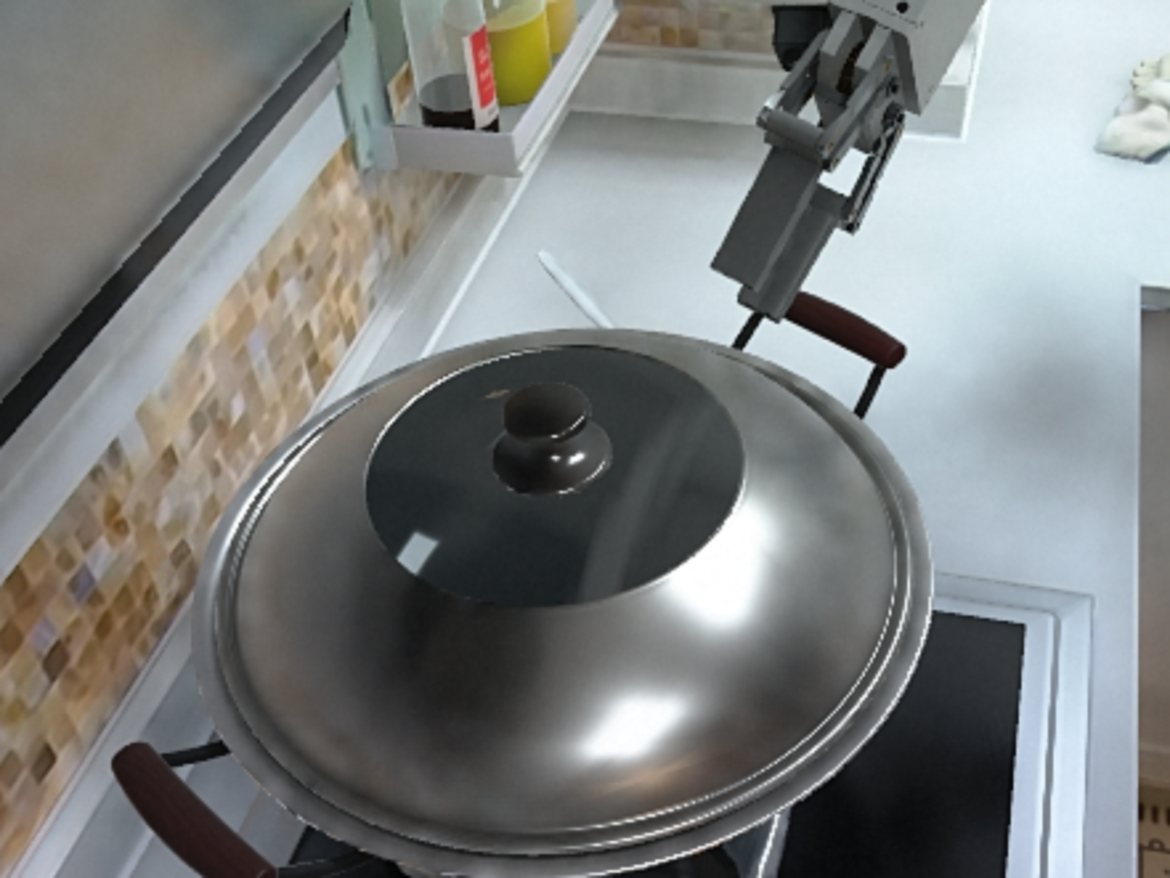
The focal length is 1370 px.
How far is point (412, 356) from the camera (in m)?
1.139
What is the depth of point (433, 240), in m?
1.175
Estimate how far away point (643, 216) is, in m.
1.292
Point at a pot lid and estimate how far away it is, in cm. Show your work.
Location: (624, 539)
Opposite edges: (218, 592), (912, 592)
Apparent size = 912 - 218 = 694 px
Physical size ≈ 36.3 cm
Depth = focal length × physical size / apparent size = 1370 × 36.3 / 694 = 71.7 cm
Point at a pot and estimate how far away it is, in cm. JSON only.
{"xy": [165, 799], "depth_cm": 61.2}
